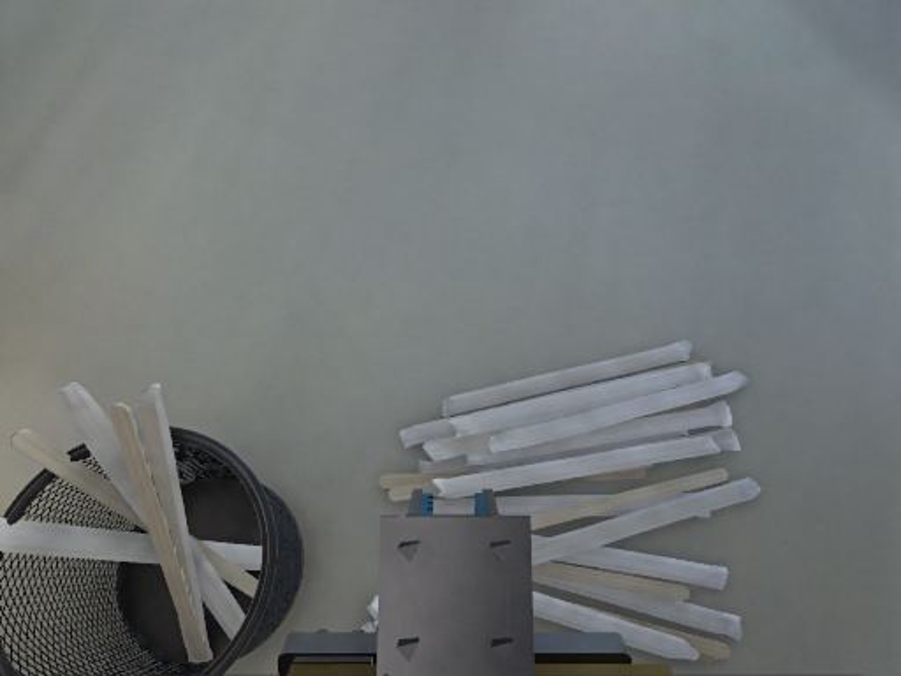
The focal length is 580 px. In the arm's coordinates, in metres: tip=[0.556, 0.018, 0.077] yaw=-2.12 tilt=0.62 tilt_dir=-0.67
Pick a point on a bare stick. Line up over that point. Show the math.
Bare stick: at (722, 650)
Where the gripper would land: (438, 526)
Gap right in the image ≈ 0.136 m
Gap up in the image ≈ -0.056 m
Image right, in the arm's axes = (cos(yaw), sin(yaw)) = (cos(-2.12), sin(-2.12)) = (-0.522, -0.853)
Image up, in the arm's axes = (-sin(yaw), cos(yaw)) = (0.853, -0.522)
Move = gap right × image right + gap up × image up = 0.136 × (-0.522, -0.853) + (-0.056) × (0.853, -0.522) = (-0.119, -0.087) m
Goal = tip + move = (0.556, 0.018) + (-0.119, -0.087) = (0.437, -0.069) m
Length of the move = √((-0.119)² + (-0.087)²) = 0.147 m
Already lined up (within 0.02 m)? 0.147 ≥ 0.02, so no
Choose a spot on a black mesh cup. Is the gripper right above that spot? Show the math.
Black mesh cup: at (238, 502)
Where the gripper would land: (438, 526)
Gap right in the image ≈ -0.098 m
Gap up in the image ≈ 0.011 m
Image right, in the arm's axes = (cos(yaw), sin(yaw)) = (cos(-2.12), sin(-2.12)) = (-0.522, -0.853)
Image up, in the arm's axes = (-sin(yaw), cos(yaw)) = (0.853, -0.522)
Move = gap right × image right + gap up × image up = -0.098 × (-0.522, -0.853) + 0.011 × (0.853, -0.522) = (0.061, 0.078) m
Goal = tip + move = (0.556, 0.018) + (0.061, 0.078) = (0.617, 0.096) m
Length of the move = √(0.061² + 0.078²) = 0.099 m
Lined up (within 0.02 m)? 0.099 ≥ 0.02, so no
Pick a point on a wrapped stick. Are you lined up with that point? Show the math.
Wrapped stick: at (731, 440)
Where the gripper would land: (438, 526)
Gap right in the image ≈ 0.160 m
Gap up in the image ≈ 0.044 m
Image right, in the arm's axes = (cos(yaw), sin(yaw)) = (cos(-2.12), sin(-2.12)) = (-0.522, -0.853)
Image up, in the arm's axes = (-sin(yaw), cos(yaw)) = (0.853, -0.522)
Move = gap right × image right + gap up × image up = 0.160 × (-0.522, -0.853) + 0.044 × (0.853, -0.522) = (-0.046, -0.159) m
Goal = tip + move = (0.556, 0.018) + (-0.046, -0.159) = (0.510, -0.141) m
Length of the move = √((-0.046)² + (-0.159)²) = 0.166 m
Lined up (within 0.02 m)? 0.166 ≥ 0.02, so no
